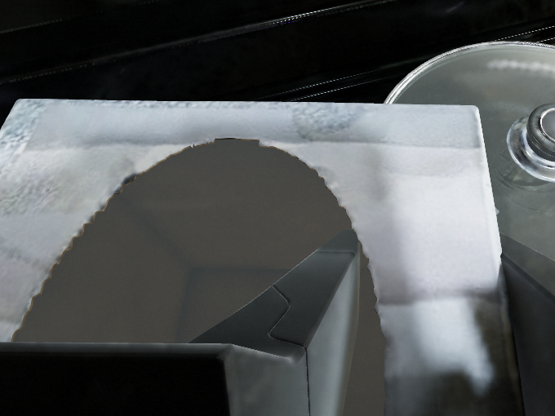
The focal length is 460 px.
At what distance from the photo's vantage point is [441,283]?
83mm

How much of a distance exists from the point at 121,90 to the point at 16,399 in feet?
1.474

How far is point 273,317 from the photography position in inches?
2.61

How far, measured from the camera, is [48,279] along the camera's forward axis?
0.319ft

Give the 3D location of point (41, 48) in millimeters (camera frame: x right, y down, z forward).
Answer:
(-178, -127, 386)

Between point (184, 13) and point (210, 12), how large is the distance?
0.020 m

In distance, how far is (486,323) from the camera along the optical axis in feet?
0.259

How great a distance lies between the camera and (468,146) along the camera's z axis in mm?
94

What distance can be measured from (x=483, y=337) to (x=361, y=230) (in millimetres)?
29

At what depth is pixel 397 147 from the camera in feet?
0.320

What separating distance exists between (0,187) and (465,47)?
0.378 metres

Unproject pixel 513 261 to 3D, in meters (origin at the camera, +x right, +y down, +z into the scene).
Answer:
(0.043, 0.010, 0.079)

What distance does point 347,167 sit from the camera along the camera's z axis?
98 millimetres

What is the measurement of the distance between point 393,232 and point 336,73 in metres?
0.408

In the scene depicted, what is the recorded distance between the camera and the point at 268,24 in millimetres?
412

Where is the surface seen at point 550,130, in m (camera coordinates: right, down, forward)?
(0.184, -0.052, 0.275)

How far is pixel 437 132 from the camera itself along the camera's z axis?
0.318 feet
